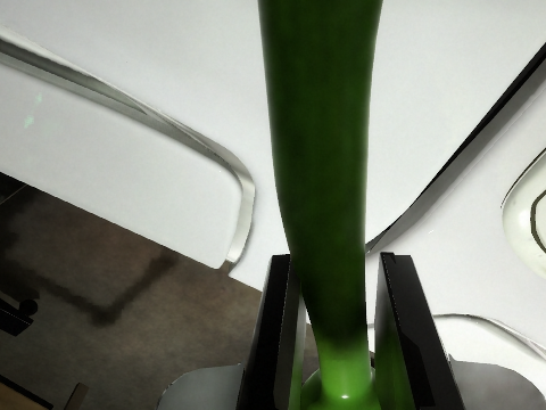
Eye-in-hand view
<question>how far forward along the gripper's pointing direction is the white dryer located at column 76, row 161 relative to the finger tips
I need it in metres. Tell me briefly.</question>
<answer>About 0.174 m, forward only.</answer>
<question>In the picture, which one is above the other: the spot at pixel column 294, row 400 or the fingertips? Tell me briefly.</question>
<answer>In the picture, the fingertips are above the spot at pixel column 294, row 400.</answer>
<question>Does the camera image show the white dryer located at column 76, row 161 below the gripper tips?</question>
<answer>No.</answer>
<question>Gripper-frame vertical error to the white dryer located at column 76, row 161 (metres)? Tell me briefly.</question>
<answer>Shift 0.042 m down.</answer>
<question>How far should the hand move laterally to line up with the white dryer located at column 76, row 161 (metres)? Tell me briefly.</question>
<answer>From here, 0.157 m left.</answer>
